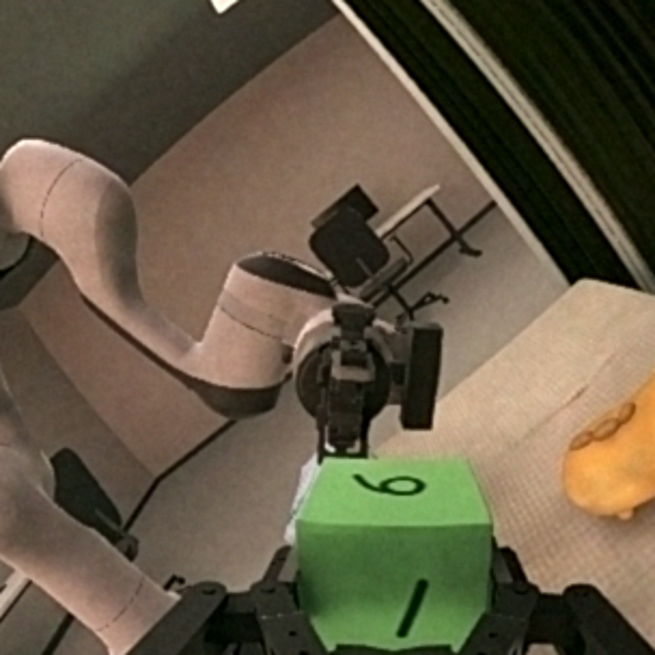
Between the yellow plush toy located at (628, 453) and the spot at (110, 186), the one more in the foreground is the yellow plush toy located at (628, 453).
Seen from the camera, of the spot at (350, 634) and the spot at (440, 431) the further one is the spot at (440, 431).
A string stretched from the yellow plush toy located at (628, 453) to the spot at (110, 186) would measure 53.2cm.
In this image, the depth of the spot at (552, 623) is roughly 12.0cm.
The estimated distance from the spot at (82, 229) to the spot at (395, 479) is 41.2cm.
Of the two, the spot at (82, 229) and the spot at (395, 479), the one nearest the camera is the spot at (395, 479).
The estimated depth of the spot at (427, 397) from the camera is 39.2cm.
The actual distance between the spot at (440, 431) and the spot at (552, 623) is close to 57.1cm.
